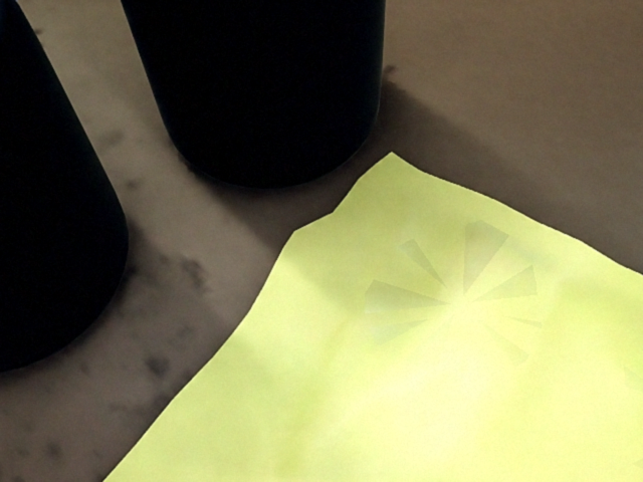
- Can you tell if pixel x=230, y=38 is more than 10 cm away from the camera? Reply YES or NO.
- YES
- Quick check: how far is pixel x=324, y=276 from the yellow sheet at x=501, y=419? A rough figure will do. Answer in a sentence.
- The straight-line distance between pixel x=324, y=276 and the yellow sheet at x=501, y=419 is 6 cm.
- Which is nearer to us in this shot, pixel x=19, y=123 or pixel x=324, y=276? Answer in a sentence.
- Comparing pixel x=19, y=123 with pixel x=324, y=276, the nearer to the camera is pixel x=19, y=123.
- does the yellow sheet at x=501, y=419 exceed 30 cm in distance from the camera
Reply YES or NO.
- NO
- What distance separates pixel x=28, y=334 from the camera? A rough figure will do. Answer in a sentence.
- The distance between the lens and pixel x=28, y=334 is 17 cm.
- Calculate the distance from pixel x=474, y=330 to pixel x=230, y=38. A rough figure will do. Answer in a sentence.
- The real-world distance between pixel x=474, y=330 and pixel x=230, y=38 is approximately 10 cm.
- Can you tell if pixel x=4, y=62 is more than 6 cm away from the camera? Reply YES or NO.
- YES
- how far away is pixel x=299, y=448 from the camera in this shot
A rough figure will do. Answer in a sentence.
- Pixel x=299, y=448 appears at a camera distance of 17 cm.
